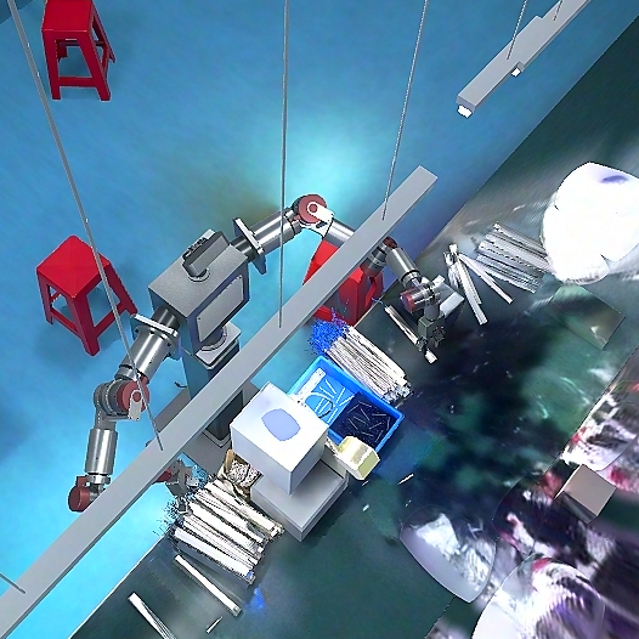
When you look at this picture and think about how far things are from the camera, which would you say is nearer, the white bag at pixel (560, 238) or the pale bag at pixel (525, 637)? Answer: pale bag
depth from camera for pixel (224, 469)
(Unit: centimeters) Digits only. Answer: 294
Check which of pixel (584, 310) and pixel (142, 586) is farther from the camera. Answer: pixel (584, 310)
What's the camera depth reading for pixel (372, 462)? (Unit: centimeters) Digits only. Answer: 271
